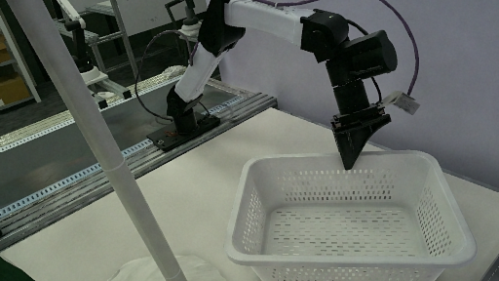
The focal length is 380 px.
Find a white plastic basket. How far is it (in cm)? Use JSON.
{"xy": [261, 171], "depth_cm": 75.6}
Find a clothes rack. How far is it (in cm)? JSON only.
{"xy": [47, 32], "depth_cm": 27.6}
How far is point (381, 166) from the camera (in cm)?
71.7
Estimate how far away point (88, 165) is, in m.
1.038
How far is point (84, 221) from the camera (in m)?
0.837
